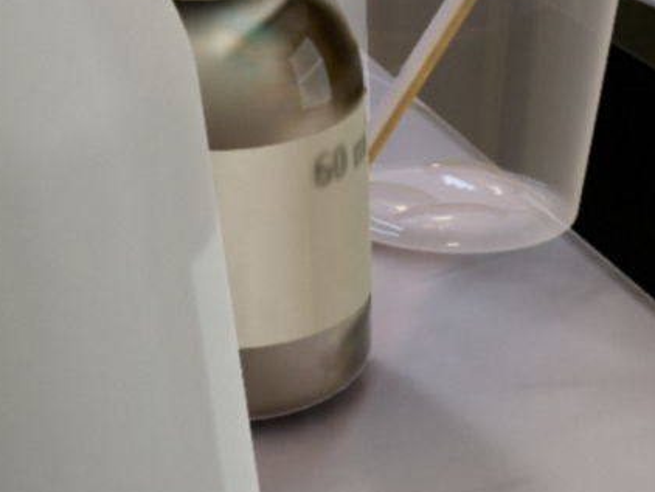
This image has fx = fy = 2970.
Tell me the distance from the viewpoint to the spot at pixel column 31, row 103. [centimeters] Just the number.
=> 26.5
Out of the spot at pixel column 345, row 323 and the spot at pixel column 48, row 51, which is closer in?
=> spot at pixel column 48, row 51
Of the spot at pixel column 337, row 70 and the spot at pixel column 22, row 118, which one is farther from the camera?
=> spot at pixel column 337, row 70
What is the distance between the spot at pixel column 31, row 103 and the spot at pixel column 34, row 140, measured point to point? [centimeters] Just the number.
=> 0.3
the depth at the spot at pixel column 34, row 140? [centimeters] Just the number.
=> 26.5
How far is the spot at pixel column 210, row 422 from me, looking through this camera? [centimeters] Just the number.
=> 28.8
